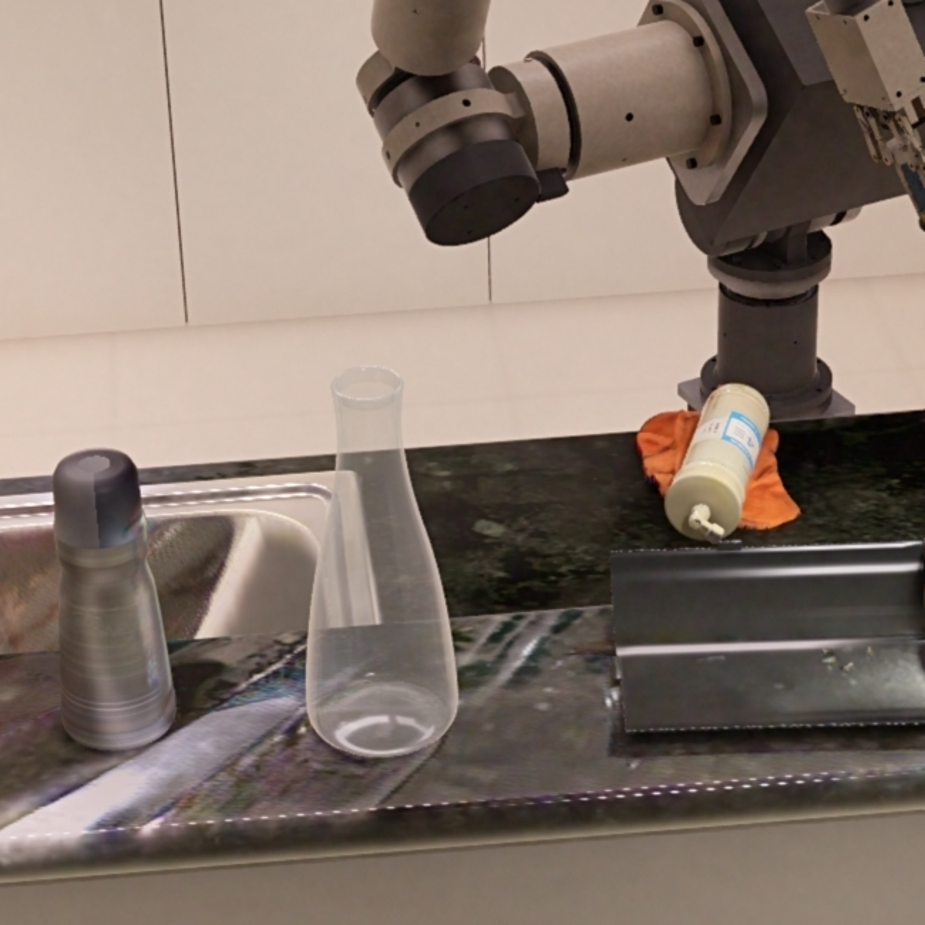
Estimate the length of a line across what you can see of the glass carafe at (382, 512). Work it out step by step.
True size ~ 25.2 cm
Endpoints: (382, 367), (382, 756)
Size in pixels = 756 - 367 = 389 px
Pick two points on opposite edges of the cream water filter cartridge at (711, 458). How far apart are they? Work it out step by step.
True size ~ 5.7 cm
Endpoints: (688, 448), (751, 476)
Size in pixels = sqrt((751 - 688)**2 + (476 - 448)**2) = 69 px
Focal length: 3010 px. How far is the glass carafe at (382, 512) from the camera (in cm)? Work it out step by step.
Depth = focal length * true size / size in pixels = 3010 * 25.2 / 389 = 195.0 cm
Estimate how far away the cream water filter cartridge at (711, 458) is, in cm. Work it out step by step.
Depth = focal length * true size / size in pixels = 3010 * 5.7 / 69 = 248.7 cm
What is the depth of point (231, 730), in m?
1.948
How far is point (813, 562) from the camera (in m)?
2.033
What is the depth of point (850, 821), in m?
1.930
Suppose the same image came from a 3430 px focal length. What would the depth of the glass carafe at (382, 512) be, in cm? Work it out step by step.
Depth = focal length * true size / size in pixels = 3430 * 25.2 / 389 = 222.2 cm
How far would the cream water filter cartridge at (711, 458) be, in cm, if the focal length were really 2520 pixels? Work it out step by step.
Depth = focal length * true size / size in pixels = 2520 * 5.7 / 69 = 208.2 cm
